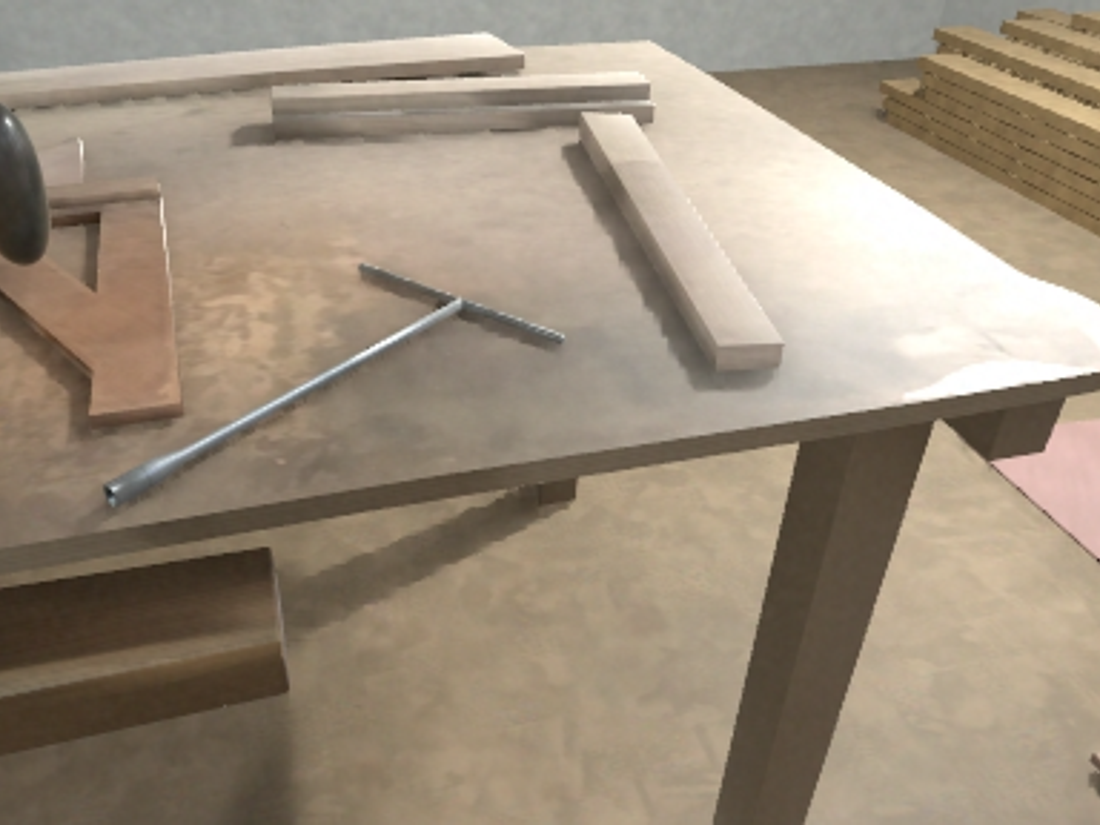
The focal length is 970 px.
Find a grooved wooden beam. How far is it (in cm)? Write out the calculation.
Pixel: (290, 121)
Edges: (272, 113), (649, 96)
Size in pixels = √((649 − 272)² + (113 − 96)²) = 377 px
True size ≈ 42.3 cm
Depth = focal length × true size ÷ size in pixels = 970 × 42.3 ÷ 377 = 108.8 cm
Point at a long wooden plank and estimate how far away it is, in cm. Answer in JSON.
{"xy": [75, 78], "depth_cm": 116.4}
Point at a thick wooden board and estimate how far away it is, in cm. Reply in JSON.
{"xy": [729, 302], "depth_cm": 70.4}
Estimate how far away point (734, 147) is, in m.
1.055
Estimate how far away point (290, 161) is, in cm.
98.3
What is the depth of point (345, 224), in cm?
85.5
